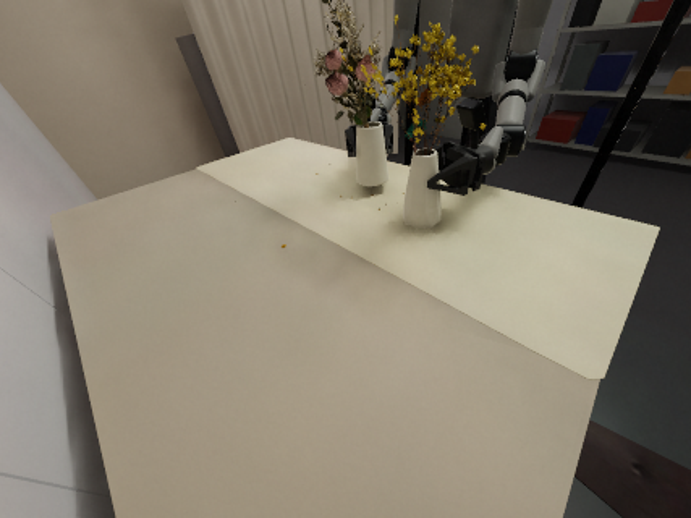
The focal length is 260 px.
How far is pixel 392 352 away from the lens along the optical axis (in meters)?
0.314

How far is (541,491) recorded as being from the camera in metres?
0.201

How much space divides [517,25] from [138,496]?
3.440 ft

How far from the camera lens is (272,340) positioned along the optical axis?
352 mm

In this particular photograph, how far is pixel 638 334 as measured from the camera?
1031 millimetres

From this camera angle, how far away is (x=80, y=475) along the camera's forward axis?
0.339 meters

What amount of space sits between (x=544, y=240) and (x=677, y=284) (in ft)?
5.114

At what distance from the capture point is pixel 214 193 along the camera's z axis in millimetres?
750

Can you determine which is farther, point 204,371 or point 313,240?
point 313,240

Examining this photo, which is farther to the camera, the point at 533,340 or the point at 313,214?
the point at 313,214

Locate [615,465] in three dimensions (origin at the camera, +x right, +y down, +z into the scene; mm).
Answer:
(851, 648, 741)

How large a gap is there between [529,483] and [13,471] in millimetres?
483

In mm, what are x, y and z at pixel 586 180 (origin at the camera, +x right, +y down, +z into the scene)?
(1019, -330, 1003)

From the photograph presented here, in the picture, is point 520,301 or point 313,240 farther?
point 313,240

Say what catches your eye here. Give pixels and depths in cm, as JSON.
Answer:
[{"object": "white vase", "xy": [419, 212], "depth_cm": 47.6}, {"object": "yellow flower bouquet", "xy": [437, 36], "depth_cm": 33.0}, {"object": "white flower bouquet", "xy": [335, 88], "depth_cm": 47.3}]

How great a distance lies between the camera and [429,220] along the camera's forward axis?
0.483 m

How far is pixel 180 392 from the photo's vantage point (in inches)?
12.47
